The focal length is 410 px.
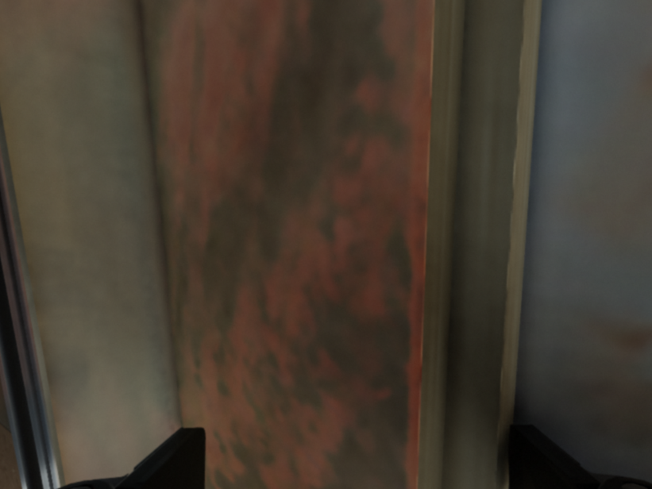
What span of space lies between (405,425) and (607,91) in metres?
0.091

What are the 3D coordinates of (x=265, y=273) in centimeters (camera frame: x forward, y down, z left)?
(11.8, 0.8, 1.7)

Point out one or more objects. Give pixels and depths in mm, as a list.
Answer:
- wooden plank [500, 117]: 89 mm

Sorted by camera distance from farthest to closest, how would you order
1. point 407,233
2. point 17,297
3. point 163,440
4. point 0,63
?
point 163,440 > point 17,297 > point 0,63 > point 407,233

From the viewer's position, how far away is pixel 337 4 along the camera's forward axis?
9.2 centimetres

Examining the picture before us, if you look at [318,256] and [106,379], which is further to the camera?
[106,379]

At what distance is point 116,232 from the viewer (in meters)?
0.136

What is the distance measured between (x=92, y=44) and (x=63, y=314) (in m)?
0.079

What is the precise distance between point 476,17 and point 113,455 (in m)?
0.168

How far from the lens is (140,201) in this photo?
0.142m

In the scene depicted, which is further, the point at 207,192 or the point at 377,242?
the point at 207,192

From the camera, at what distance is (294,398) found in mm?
118

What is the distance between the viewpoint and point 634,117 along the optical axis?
0.289ft

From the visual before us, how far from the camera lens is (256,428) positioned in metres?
0.131

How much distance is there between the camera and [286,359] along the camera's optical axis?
118 millimetres

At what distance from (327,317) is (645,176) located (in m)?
0.082

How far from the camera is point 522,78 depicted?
8.7 centimetres

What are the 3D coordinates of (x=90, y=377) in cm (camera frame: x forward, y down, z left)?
(13.3, 4.2, 7.4)
